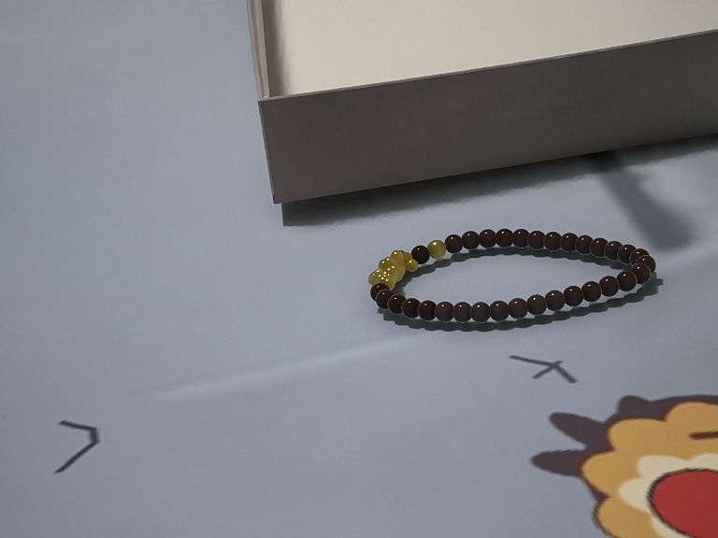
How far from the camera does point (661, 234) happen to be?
472mm

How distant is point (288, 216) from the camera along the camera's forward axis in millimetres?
530

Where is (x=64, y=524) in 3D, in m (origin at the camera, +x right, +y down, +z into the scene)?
(-0.068, 0.059, 0.388)

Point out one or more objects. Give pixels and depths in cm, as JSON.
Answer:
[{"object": "dark red bead bracelet", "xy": [570, 241], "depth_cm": 46.7}]

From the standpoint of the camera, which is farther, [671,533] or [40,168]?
[40,168]

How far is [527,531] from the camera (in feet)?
1.154

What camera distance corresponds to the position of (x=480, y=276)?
0.469 meters

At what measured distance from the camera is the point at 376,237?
50.4 centimetres

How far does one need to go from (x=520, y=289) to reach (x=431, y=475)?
3.65 inches

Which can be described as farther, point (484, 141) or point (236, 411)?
point (484, 141)

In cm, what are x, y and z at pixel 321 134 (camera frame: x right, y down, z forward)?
(-1.1, -4.1, 51.2)

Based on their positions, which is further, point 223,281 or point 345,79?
point 345,79

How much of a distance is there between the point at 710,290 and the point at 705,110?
9.5 centimetres

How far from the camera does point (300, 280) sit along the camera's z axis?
0.488 metres

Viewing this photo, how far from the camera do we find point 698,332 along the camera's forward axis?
42.0cm

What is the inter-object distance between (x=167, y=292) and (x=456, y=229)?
0.087 meters

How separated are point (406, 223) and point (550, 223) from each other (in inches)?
1.78

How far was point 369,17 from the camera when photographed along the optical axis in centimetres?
66.6
